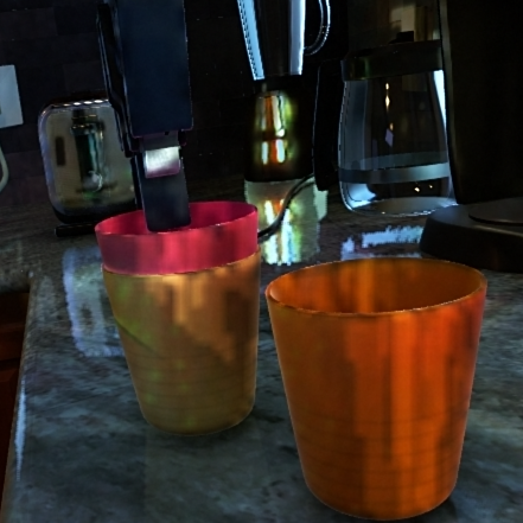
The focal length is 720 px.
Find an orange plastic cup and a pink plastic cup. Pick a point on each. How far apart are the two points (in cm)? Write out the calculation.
Orange plastic cup: at (364, 413), depth ≈ 24.2 cm
Pink plastic cup: at (204, 248), depth ≈ 30.8 cm
Offset in the image plane ≈ 8.2 cm
Depth offset = 30.8 − 24.2 = 6.6 cm
Distance = √(offset in the image plane² + depth offset²) = √(8.2² + 6.6²) = 10.5 cm
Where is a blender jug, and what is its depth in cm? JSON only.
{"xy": [260, 18], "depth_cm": 119.4}
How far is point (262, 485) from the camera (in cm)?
30.2
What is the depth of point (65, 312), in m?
0.60
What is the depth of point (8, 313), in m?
0.88
